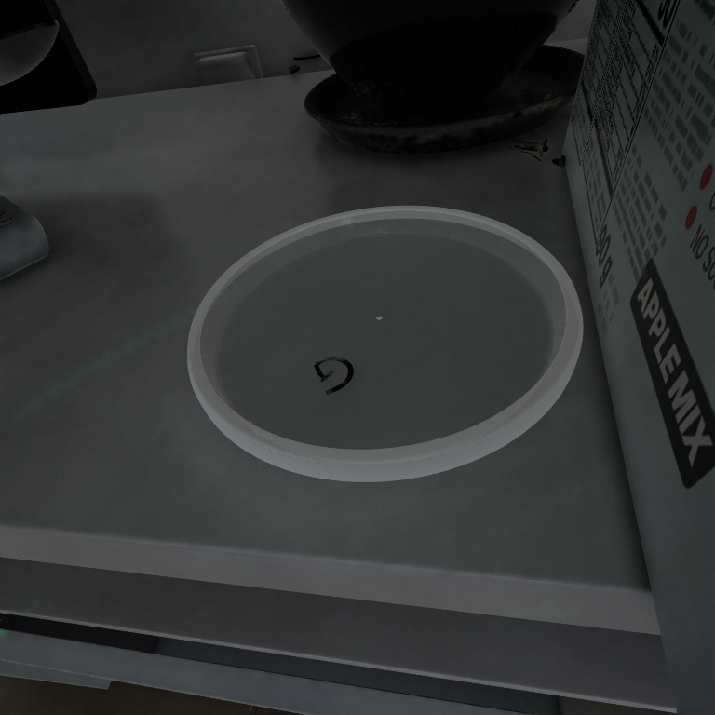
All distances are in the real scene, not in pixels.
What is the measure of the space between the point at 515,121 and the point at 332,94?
158mm

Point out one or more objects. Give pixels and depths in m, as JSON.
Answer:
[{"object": "round tub lid", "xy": [330, 330], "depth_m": 0.129}]

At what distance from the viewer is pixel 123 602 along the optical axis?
0.280m

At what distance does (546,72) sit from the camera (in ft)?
0.922

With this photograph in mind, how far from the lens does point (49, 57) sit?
0.256m

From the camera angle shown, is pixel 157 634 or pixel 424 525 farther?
pixel 157 634

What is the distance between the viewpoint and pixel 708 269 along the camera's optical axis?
63mm

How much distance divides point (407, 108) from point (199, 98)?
25.5cm

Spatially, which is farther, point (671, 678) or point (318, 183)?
point (318, 183)

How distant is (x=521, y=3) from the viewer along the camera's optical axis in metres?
0.179

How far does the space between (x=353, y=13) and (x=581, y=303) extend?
173 millimetres

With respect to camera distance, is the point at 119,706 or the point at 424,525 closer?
the point at 424,525

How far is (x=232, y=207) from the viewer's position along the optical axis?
0.207 metres

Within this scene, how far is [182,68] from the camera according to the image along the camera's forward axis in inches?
18.70

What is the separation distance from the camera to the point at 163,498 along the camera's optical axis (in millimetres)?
97

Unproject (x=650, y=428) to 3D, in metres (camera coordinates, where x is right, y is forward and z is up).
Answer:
(0.057, 0.078, -0.014)

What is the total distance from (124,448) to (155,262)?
0.328 ft

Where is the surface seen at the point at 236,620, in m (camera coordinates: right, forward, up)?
(-0.080, 0.263, -0.175)
